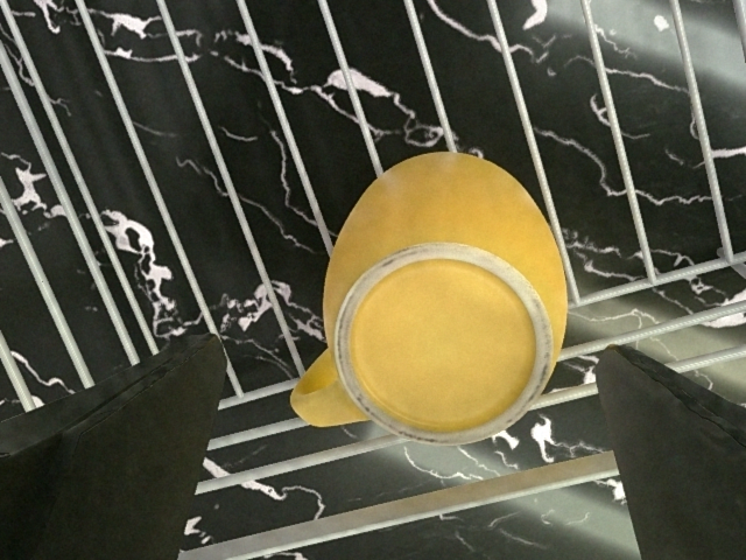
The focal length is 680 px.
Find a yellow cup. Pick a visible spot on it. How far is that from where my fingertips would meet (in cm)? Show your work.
Where the fingertips would meet: pixel (404, 336), depth ≈ 14.5 cm
Yellow cup: pixel (469, 365), depth ≈ 17.7 cm
Ahead = object depth − fingertip depth = 17.7 − 14.5 = 3.2 cm
Right of the fingertips ≈ 1.8 cm
Down from the fingertips ≈ 1.0 cm
Straight-line distance = √(ahead² + right² + down²) = √(3.2² + 1.8² + 1.0²) = 3.8 cm
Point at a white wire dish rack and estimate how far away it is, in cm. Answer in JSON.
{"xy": [247, 544], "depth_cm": 21.2}
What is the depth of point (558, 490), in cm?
31.9
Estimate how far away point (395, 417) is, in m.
0.181
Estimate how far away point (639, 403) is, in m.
0.125
